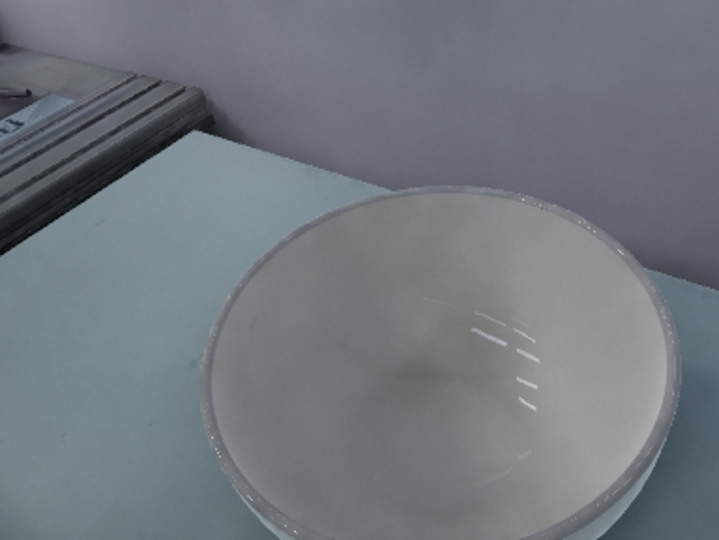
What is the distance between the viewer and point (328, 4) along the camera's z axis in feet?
1.012

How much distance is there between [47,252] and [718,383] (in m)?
0.315

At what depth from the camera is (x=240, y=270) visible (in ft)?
0.908

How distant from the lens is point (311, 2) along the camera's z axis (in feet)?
1.033

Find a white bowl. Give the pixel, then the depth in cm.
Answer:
(386, 383), 20.2 cm

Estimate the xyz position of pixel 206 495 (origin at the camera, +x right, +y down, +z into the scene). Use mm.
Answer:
(-51, 75, 196)

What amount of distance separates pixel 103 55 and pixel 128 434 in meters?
0.377

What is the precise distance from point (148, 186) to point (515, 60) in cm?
21.7

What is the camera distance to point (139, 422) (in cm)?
22.3

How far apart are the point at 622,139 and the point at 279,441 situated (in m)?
0.197

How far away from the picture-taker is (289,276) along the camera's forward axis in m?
0.187

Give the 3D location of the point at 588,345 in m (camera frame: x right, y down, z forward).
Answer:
(0.070, 0.023, 0.173)

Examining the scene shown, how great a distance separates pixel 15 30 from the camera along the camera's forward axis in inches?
21.87

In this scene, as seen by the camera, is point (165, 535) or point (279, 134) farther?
point (279, 134)

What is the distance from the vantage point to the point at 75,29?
487mm

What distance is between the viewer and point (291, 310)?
0.190 m

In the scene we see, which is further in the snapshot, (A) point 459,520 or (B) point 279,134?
(B) point 279,134
